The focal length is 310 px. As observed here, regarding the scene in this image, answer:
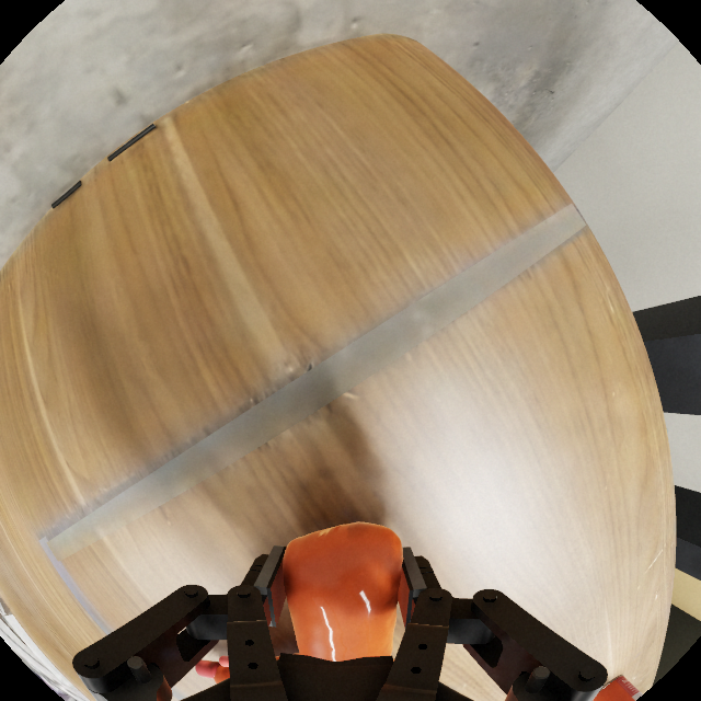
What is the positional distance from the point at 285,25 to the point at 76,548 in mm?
409

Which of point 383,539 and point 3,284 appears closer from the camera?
point 383,539

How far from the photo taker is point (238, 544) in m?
0.138

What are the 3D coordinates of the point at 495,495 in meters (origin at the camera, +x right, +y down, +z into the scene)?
(0.079, 0.079, 0.144)

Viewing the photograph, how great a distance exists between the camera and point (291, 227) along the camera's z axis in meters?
0.151

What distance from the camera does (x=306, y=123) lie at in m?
0.157

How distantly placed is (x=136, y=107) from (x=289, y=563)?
0.952ft

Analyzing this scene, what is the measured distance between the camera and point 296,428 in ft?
0.472

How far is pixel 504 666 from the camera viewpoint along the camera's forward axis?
0.050 m

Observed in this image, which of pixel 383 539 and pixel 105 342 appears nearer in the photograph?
pixel 383 539

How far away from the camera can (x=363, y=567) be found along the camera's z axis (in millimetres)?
94

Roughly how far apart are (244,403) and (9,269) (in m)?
0.258

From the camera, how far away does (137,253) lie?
0.484 feet

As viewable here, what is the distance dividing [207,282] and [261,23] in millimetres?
193

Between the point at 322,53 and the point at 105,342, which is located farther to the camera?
the point at 322,53

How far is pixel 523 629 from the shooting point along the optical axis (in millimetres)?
55

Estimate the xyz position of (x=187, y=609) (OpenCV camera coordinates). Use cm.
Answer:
(-5.2, 8.3, 6.5)
